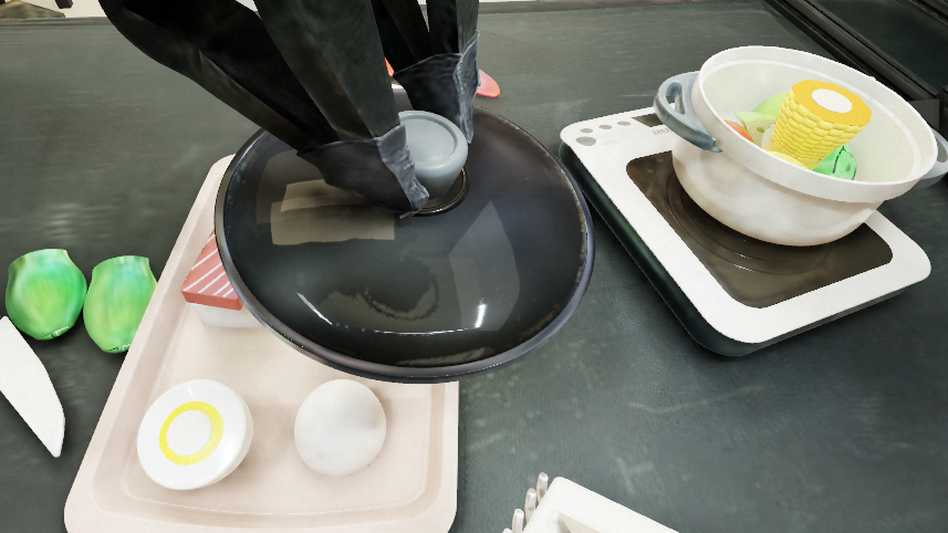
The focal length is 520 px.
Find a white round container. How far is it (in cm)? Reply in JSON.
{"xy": [756, 175], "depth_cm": 25.2}
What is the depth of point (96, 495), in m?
0.200
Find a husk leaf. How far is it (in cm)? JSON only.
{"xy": [40, 299], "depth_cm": 25.3}
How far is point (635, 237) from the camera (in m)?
0.288
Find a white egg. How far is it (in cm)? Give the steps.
Pixel: (202, 452)
Endpoints: (157, 399), (231, 473)
Apparent size = sqrt((231 - 157)^2 + (473 - 399)^2) = 105 px
Real size: about 4.1 cm
Distance from the camera = focal length * real size / apparent size = 520 * 4.1 / 105 = 20.3 cm
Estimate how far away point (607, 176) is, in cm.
30.8
